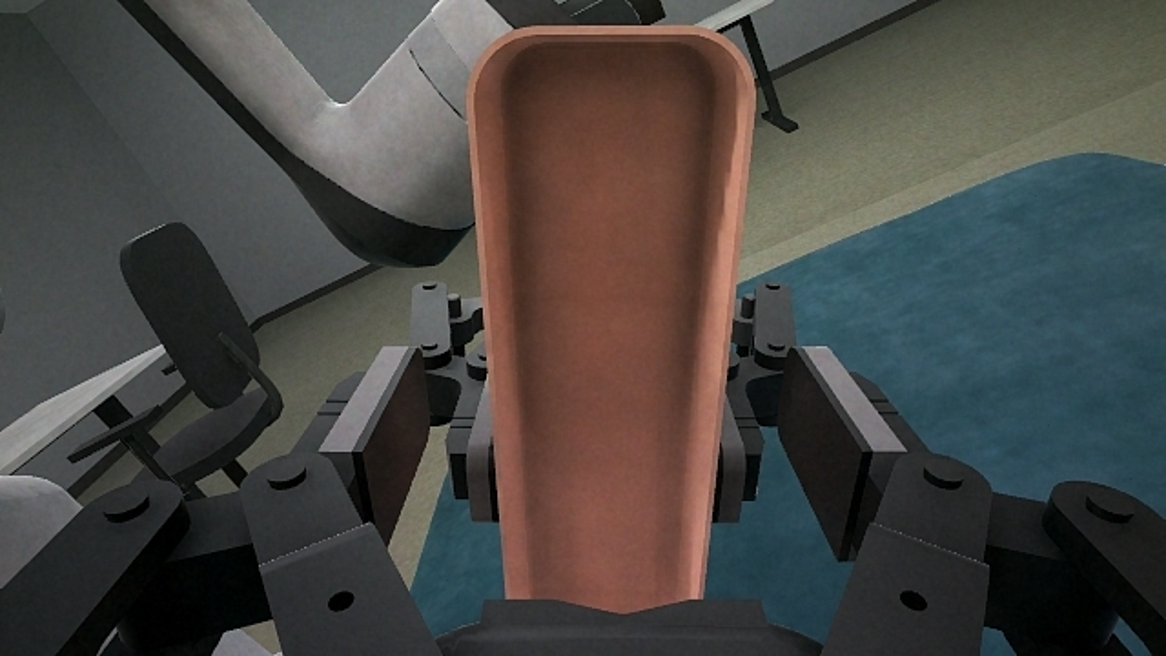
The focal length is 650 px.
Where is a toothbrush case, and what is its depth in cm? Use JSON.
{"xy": [571, 190], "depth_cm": 13.0}
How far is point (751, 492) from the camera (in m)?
0.16
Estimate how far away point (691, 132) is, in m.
0.12
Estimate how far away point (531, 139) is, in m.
0.13
